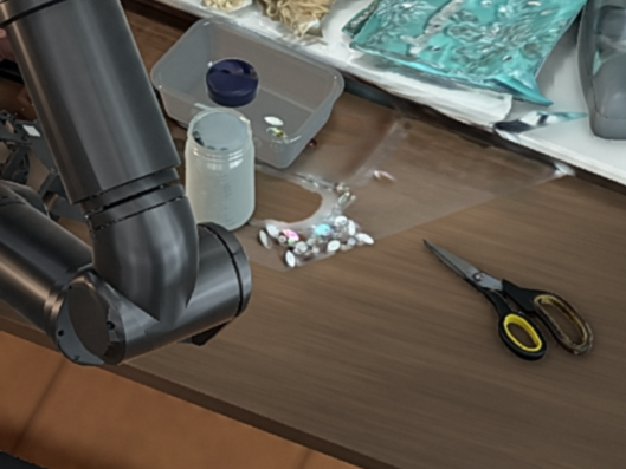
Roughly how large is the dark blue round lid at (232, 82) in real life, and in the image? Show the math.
Real size: about 5.3 cm
Endpoints: (205, 82), (259, 82)
Apparent size = 259 - 205 = 54 px
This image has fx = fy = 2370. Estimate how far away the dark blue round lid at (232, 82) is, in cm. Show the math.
Depth = focal length * real size / apparent size = 2370 * 5.3 / 54 = 232.6 cm
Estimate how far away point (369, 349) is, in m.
2.185
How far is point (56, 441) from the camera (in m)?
2.981
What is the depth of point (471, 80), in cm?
229.6
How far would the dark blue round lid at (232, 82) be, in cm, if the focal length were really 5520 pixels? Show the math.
Depth = focal length * real size / apparent size = 5520 * 5.3 / 54 = 541.8 cm
